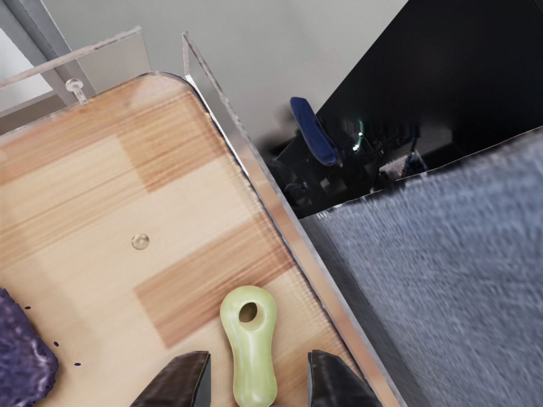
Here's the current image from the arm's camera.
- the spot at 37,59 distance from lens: 346 mm
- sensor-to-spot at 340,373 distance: 111 mm
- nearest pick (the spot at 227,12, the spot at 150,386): The spot at 150,386
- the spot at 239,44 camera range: 739 mm
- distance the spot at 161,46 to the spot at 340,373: 739 mm
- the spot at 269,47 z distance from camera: 752 mm
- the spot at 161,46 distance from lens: 702 mm
